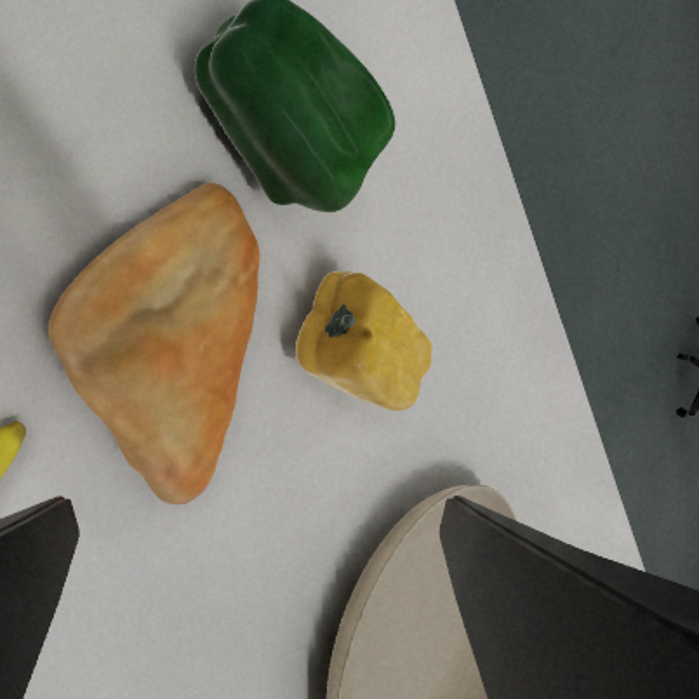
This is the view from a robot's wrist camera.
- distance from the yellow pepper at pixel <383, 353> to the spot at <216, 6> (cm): 19.0
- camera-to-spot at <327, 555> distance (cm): 39.2
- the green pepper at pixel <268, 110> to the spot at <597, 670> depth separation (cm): 15.2
